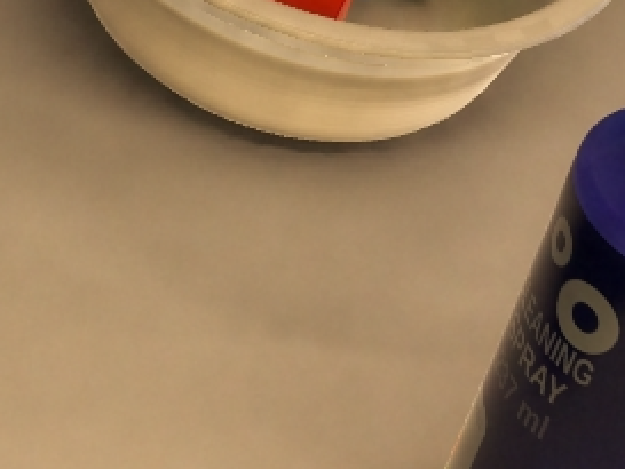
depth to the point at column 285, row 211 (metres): 1.023
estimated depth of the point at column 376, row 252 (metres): 1.021
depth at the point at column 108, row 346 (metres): 0.974
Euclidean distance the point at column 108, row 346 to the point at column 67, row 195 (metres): 0.049
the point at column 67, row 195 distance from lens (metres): 1.007
